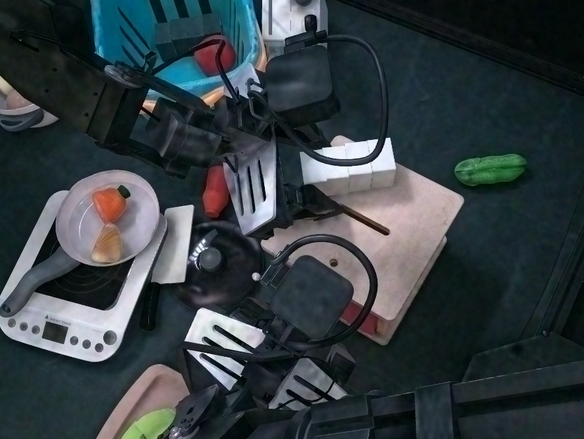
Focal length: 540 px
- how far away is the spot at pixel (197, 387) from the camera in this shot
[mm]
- Looks like 383mm.
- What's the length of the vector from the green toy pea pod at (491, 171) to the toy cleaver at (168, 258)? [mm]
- That's roughly 393mm.
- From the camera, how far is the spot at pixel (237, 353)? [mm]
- 371mm.
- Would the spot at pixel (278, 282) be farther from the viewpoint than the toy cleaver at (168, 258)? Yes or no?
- no
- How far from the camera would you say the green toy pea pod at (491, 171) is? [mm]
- I'd say 634mm.
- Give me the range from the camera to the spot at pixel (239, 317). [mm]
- Looks like 450mm.
